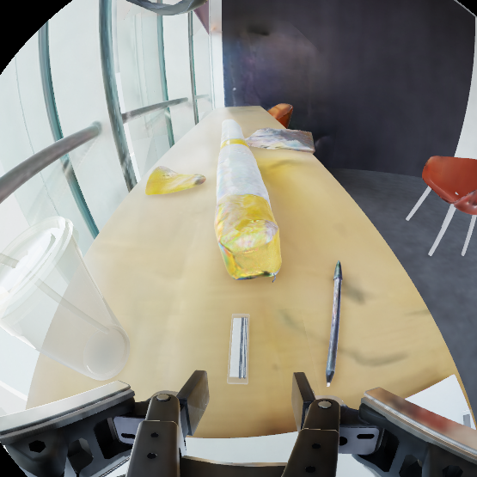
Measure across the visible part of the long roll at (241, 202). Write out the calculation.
Real size ≈ 6.6 cm
Edge pixels: (215, 210), (268, 195)
Size in the image = √((268 - 215)² + (210 - 195)²) = 55 px
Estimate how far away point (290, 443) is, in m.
0.11
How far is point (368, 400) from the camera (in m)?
0.06
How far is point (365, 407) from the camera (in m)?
0.06
